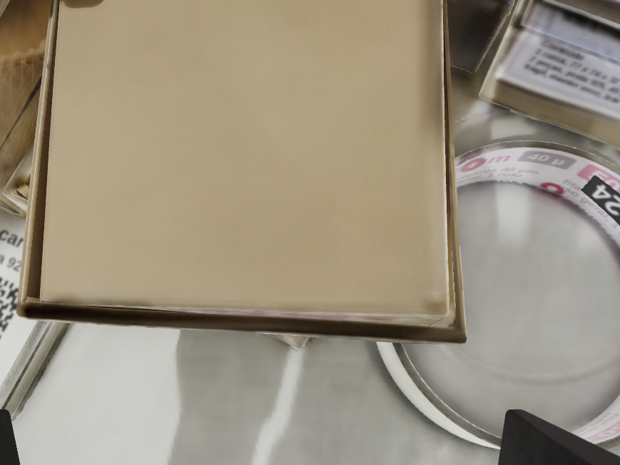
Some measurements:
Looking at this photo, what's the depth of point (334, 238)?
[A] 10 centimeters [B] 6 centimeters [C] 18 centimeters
A
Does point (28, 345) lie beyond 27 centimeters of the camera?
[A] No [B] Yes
A
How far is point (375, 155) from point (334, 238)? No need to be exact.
2 centimeters
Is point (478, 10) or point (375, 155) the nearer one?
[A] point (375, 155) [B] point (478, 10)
A
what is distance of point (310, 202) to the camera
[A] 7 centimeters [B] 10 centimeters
B
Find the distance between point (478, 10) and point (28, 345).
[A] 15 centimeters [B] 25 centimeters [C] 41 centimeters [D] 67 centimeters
A
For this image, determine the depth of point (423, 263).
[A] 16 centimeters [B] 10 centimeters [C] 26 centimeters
B
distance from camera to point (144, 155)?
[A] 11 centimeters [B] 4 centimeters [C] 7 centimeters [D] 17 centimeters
A
